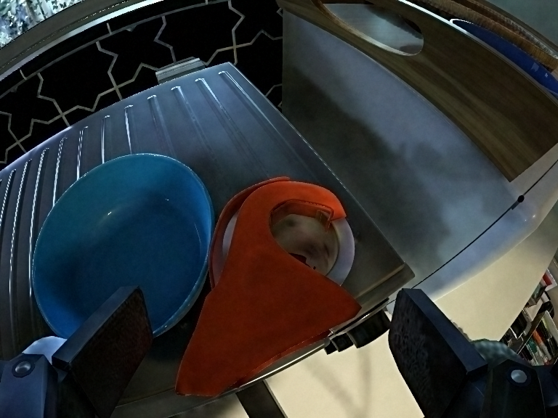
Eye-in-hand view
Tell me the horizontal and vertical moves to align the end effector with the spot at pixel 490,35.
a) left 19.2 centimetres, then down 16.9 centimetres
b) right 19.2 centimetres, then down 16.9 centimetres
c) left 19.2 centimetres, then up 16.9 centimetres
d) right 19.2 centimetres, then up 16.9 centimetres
d
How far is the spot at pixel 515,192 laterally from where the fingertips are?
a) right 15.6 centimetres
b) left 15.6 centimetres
a
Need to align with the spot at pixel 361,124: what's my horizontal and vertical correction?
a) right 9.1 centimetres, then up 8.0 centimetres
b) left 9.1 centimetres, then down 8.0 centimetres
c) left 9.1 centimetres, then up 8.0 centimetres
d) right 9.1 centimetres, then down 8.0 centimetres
a
